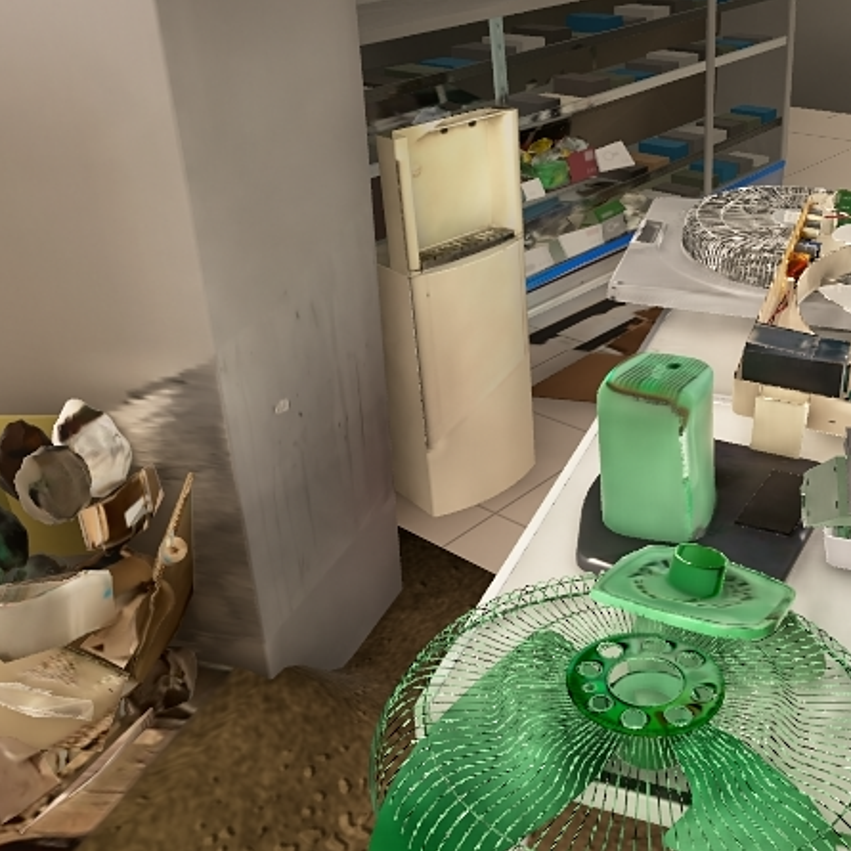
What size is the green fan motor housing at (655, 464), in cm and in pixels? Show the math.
Real size: about 16.9 cm
Edge pixels: (654, 352), (657, 540)
Size in pixels = sqrt((657 - 654)^2 + (540 - 352)^2) = 188 px
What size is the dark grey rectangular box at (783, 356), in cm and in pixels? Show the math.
Real size: about 10.4 cm
Edge pixels: (744, 349), (850, 370)
Size in pixels = sqrt((850 - 744)^2 + (370 - 349)^2) = 108 px
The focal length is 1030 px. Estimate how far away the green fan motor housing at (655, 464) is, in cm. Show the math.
Distance from the camera = focal length * real size / size in pixels = 1030 * 16.9 / 188 = 92.6 cm
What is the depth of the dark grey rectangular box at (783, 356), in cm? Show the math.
Distance from the camera = focal length * real size / size in pixels = 1030 * 10.4 / 108 = 99.2 cm
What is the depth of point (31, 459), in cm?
131.2
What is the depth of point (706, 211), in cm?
148.2
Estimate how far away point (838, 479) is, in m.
0.666
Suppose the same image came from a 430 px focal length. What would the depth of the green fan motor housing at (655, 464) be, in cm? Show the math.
Distance from the camera = focal length * real size / size in pixels = 430 * 16.9 / 188 = 38.7 cm
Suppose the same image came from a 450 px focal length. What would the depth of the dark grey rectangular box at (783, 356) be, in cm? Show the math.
Distance from the camera = focal length * real size / size in pixels = 450 * 10.4 / 108 = 43.3 cm
